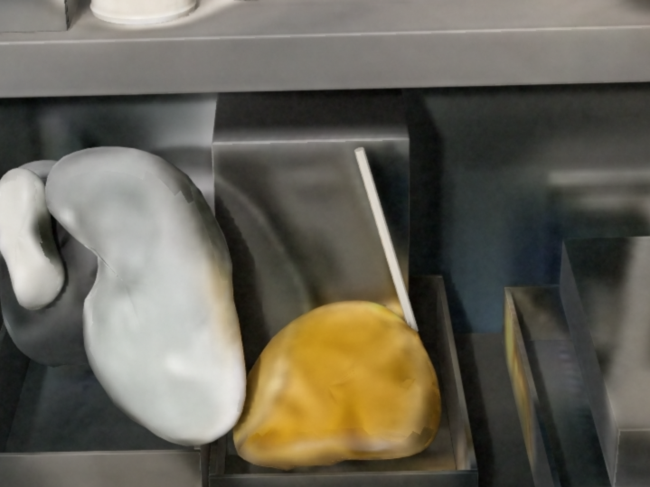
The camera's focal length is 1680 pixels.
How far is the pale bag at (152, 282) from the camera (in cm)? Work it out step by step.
True size ≈ 18.0 cm
Edge pixels: (116, 146), (195, 445)
Size in pixels = √((195 - 116)² + (445 - 146)²) = 309 px
Distance = focal length · true size / size in pixels = 1680 · 18.0 / 309 = 97.9 cm
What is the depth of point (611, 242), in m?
1.199
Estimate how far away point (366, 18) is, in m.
0.862
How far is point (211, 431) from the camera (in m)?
0.984
